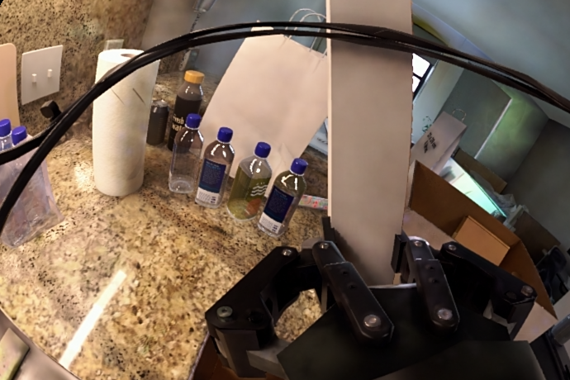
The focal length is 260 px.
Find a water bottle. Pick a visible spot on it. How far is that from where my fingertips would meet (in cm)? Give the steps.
Where the fingertips would meet: pixel (356, 228), depth: about 17.3 cm
Water bottle: pixel (293, 186), depth: about 49.3 cm
Ahead = object depth - fingertip depth = 49.3 - 17.3 = 32.0 cm
Right of the fingertips: about -7.1 cm
Down from the fingertips: about -5.0 cm
Straight-line distance = sqrt(ahead^2 + right^2 + down^2) = sqrt(32.0^2 + (-7.1)^2 + (-5.0)^2) = 33.2 cm
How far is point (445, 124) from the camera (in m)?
0.929
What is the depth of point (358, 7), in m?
0.102
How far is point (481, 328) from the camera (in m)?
0.071
